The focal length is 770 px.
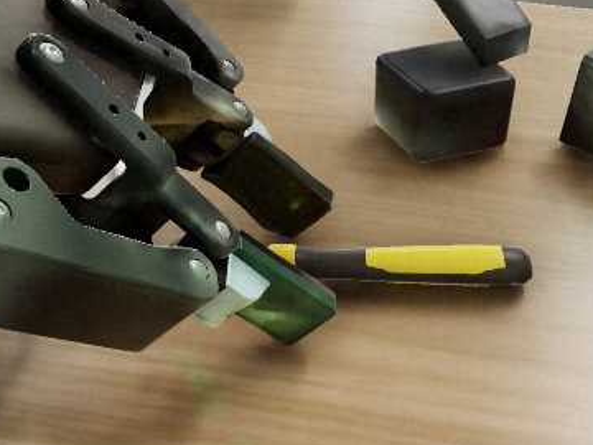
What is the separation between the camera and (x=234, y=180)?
9.76 inches

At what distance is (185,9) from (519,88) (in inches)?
6.40

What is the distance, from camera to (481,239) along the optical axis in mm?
263

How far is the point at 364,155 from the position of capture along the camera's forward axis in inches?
11.81

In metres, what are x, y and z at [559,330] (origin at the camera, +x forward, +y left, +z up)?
(0.232, -0.081, -0.034)

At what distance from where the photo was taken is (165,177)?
189 millimetres

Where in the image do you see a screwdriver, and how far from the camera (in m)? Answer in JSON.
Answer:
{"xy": [435, 271], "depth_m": 0.236}

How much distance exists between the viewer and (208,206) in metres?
0.197

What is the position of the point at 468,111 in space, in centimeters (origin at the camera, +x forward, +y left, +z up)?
(28.3, -6.4, 4.2)

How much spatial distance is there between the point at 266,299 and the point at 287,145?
0.105m

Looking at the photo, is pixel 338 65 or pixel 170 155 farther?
pixel 338 65

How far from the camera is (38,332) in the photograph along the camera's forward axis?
0.560 ft

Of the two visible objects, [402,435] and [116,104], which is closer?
[116,104]

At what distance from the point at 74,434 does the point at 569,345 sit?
0.470 ft

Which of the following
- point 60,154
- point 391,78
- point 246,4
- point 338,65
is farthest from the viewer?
point 246,4

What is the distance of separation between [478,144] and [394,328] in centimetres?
9.7

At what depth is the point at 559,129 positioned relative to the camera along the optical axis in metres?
0.312

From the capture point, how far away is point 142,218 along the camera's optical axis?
0.650 ft
